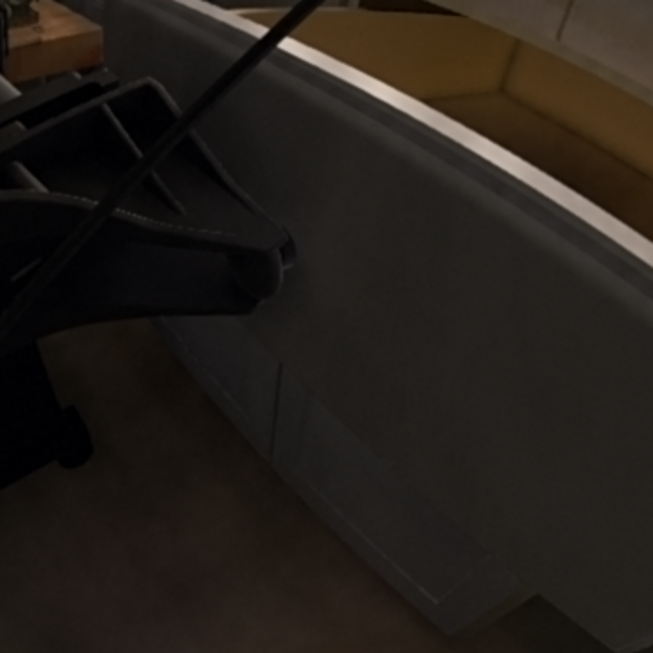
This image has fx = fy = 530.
<question>How far is point (595, 597) from where the picture was taken (millimeters)? Number only.</question>
<answer>150</answer>
<question>I want to know how far point (164, 401) is from the camera. [millimeters] Number only.</question>
<answer>1082</answer>
<question>Along the optical axis, what's the offset from point (351, 32) to point (281, 513) (millimeters)? Number only.</question>
<answer>584</answer>
